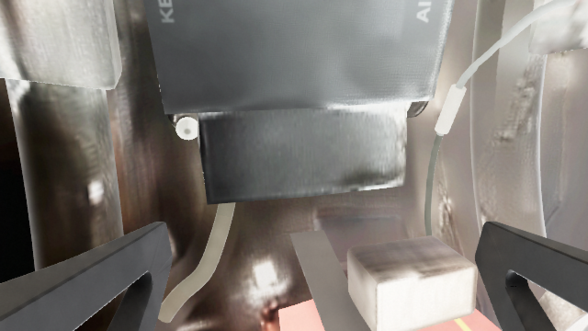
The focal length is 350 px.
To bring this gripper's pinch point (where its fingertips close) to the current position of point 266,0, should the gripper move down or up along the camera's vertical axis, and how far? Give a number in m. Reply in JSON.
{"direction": "up", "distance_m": 0.080}

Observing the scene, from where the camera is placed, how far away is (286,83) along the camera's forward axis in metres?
0.139

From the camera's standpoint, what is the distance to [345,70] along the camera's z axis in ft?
0.464

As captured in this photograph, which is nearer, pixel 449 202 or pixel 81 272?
pixel 81 272

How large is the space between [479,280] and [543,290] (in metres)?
0.039

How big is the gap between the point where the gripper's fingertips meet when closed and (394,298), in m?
0.060

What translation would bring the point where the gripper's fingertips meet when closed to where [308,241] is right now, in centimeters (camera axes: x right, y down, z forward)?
(-0.1, 2.1, 9.4)

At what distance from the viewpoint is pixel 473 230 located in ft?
0.694

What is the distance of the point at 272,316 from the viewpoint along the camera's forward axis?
0.193 m

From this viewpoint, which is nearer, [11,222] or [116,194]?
[116,194]

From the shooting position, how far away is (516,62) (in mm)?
146

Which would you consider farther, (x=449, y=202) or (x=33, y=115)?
(x=449, y=202)

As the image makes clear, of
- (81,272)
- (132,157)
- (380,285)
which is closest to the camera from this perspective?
(81,272)

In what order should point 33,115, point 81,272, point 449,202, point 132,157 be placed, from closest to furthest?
point 81,272 → point 33,115 → point 132,157 → point 449,202

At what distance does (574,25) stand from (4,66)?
0.197 metres

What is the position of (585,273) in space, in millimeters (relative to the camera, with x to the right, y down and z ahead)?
(55, 20, 67)

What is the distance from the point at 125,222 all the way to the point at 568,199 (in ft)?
0.835

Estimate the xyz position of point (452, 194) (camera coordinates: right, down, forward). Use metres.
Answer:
(0.094, 0.017, 0.210)

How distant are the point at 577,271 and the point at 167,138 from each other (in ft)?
0.579

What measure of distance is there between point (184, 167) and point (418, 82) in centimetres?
12.6

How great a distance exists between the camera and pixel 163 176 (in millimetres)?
188

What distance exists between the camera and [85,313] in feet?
0.210

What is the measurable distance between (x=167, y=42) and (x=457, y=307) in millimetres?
160

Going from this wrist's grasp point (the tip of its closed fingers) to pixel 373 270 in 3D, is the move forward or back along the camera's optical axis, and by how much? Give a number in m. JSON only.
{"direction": "forward", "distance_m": 0.043}

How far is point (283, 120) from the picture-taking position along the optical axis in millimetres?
146

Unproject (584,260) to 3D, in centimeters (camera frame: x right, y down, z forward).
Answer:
(5.6, 1.8, 6.7)

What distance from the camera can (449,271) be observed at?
0.483 ft
